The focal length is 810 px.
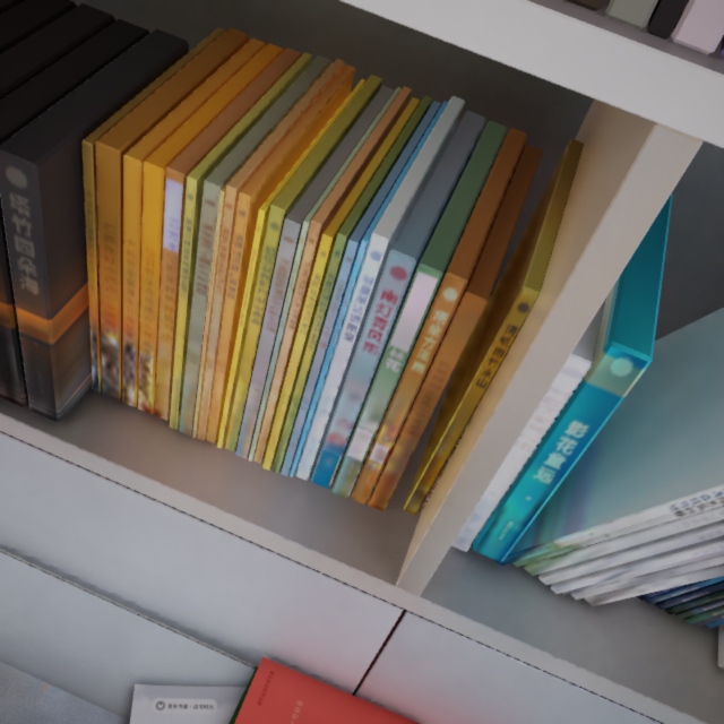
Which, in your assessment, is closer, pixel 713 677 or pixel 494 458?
pixel 494 458

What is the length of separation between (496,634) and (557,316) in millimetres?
275

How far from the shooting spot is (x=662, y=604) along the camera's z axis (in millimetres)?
565

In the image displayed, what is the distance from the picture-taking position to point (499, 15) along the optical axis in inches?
10.66

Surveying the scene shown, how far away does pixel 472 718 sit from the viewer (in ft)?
2.071

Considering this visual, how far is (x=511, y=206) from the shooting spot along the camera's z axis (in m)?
0.479

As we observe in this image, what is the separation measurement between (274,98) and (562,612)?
0.388 metres

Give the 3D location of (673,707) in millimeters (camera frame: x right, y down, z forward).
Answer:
(203, 225, 525)

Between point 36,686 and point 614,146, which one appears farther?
point 36,686

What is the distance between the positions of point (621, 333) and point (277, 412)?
227mm

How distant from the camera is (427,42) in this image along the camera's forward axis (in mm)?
615

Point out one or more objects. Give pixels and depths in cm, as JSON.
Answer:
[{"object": "shelved book", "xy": [54, 371], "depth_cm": 52.2}]

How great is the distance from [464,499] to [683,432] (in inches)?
6.02

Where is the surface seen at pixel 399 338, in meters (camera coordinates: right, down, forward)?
(0.021, -0.013, 0.452)

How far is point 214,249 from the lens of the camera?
44.8 centimetres

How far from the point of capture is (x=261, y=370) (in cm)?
50.7

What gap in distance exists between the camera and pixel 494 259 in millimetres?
442
